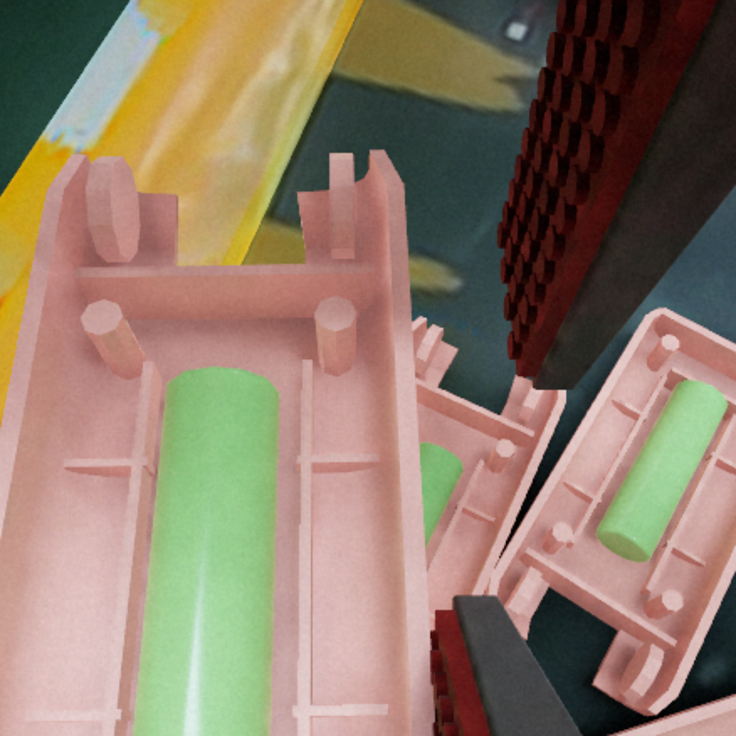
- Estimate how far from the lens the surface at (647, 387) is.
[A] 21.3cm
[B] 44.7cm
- A
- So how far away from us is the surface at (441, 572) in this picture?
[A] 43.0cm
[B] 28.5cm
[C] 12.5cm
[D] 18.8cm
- D
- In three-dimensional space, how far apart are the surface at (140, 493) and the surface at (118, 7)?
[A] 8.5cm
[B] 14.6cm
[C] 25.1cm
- C
